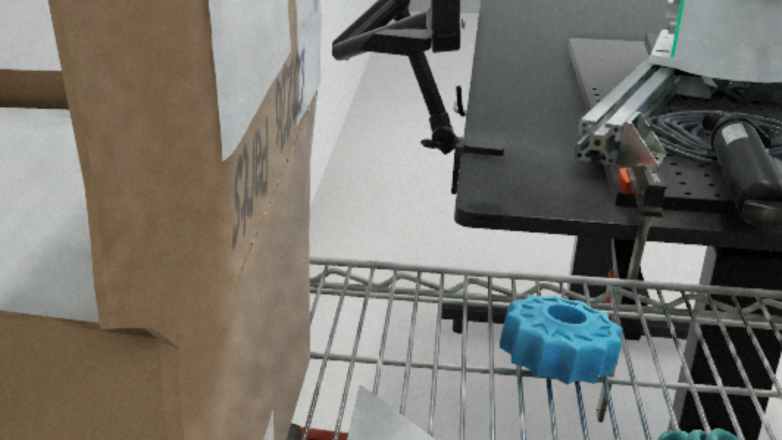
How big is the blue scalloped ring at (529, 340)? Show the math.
True size ~ 8.2 cm
Opposite edges: (503, 325), (618, 354)
Size in pixels = sqrt((618 - 503)**2 + (354 - 325)**2) = 119 px
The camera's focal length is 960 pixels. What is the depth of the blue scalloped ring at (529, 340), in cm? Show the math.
Depth = focal length * true size / size in pixels = 960 * 8.2 / 119 = 66.2 cm
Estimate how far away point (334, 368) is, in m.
2.00
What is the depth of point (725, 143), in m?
0.88
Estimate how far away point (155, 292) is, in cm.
30.5
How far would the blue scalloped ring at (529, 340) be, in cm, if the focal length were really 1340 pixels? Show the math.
Depth = focal length * true size / size in pixels = 1340 * 8.2 / 119 = 92.3 cm
